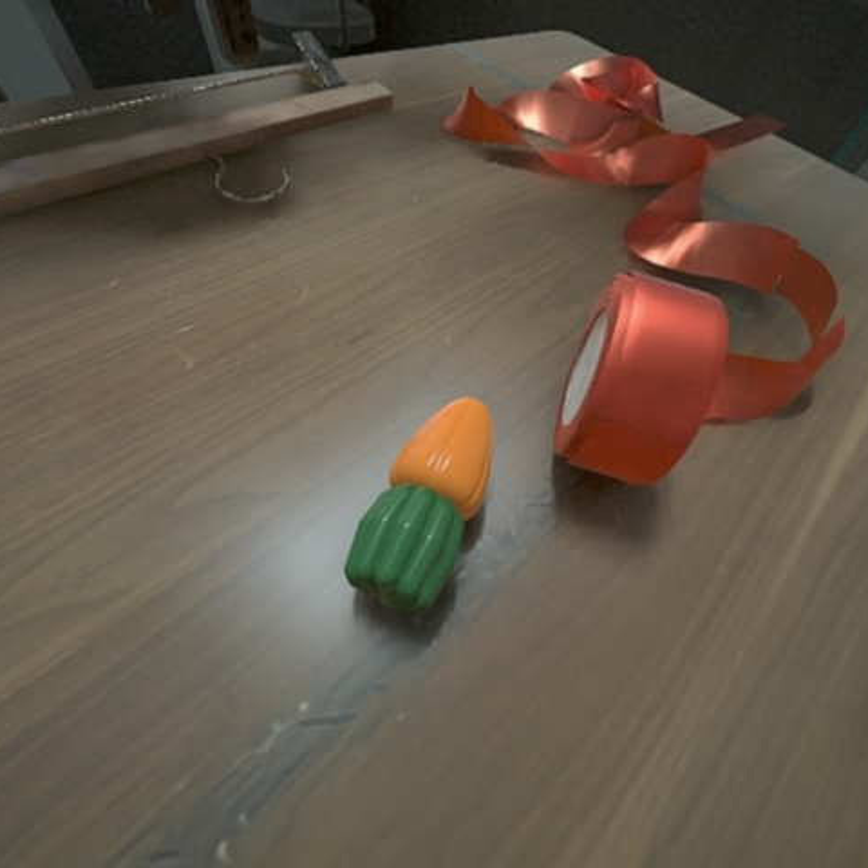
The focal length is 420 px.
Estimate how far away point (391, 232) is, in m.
0.290
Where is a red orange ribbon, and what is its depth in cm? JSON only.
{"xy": [664, 357], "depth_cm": 14.5}
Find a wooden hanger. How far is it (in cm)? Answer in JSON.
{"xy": [38, 174], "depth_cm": 24.7}
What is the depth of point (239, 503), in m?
0.176
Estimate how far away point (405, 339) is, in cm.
23.9
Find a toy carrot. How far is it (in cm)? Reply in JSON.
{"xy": [405, 566], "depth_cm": 13.8}
